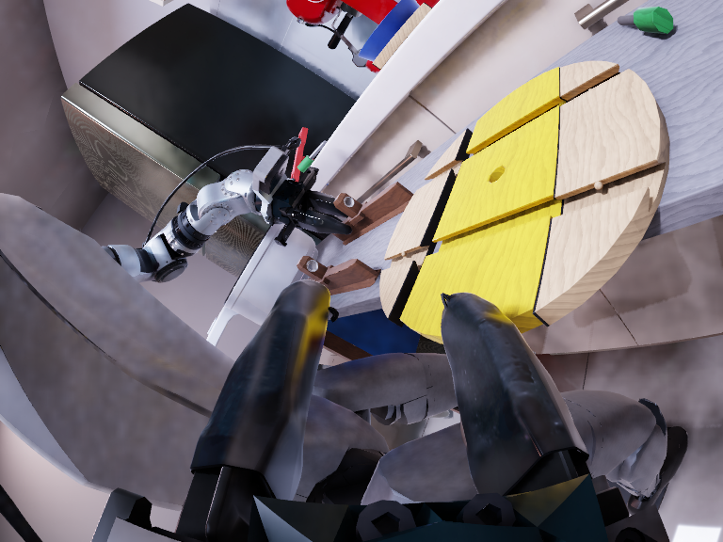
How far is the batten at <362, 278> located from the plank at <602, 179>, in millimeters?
208 millimeters
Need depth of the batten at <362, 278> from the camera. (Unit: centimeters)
28.1 centimeters
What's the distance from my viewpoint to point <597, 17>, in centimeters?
14.6 centimeters
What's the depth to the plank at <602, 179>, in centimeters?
9.7 centimeters
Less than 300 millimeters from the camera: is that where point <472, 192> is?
yes
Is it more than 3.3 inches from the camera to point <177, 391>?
yes
